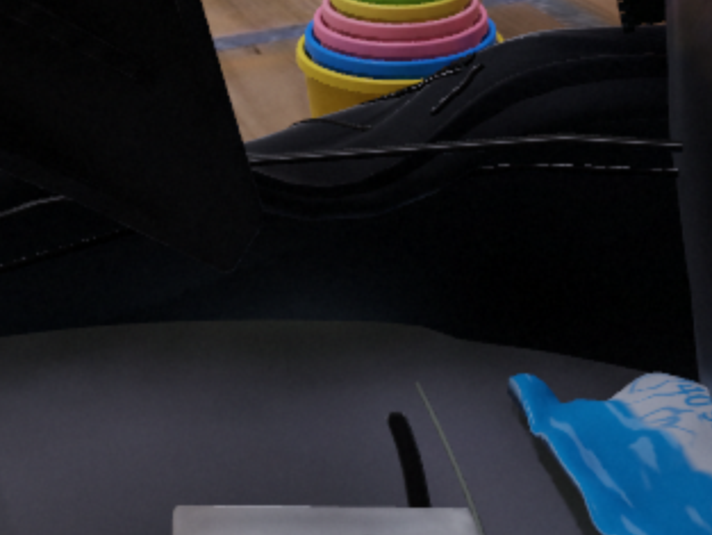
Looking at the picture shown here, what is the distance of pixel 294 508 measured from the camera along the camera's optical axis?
0.266 m

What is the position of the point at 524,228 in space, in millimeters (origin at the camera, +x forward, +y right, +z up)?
(456, 50, 12)

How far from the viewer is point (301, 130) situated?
0.422 m

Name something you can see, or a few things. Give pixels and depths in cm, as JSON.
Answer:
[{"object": "pink cup", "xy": [353, 48], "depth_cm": 59.2}]

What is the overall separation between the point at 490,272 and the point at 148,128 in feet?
0.692

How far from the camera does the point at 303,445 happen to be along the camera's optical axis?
36.6 centimetres

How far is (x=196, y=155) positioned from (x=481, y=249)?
0.680 ft

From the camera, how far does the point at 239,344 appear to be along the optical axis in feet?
1.318

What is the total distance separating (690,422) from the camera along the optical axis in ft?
1.133

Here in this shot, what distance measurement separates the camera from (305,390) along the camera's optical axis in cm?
38.5

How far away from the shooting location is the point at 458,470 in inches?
14.10

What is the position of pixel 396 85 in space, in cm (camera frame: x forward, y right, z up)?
(58.6, 1.6, 7.1)

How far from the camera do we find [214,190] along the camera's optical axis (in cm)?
25.5

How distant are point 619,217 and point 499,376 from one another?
0.089 metres

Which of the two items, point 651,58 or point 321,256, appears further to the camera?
point 321,256

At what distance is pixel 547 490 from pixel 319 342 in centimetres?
7.6
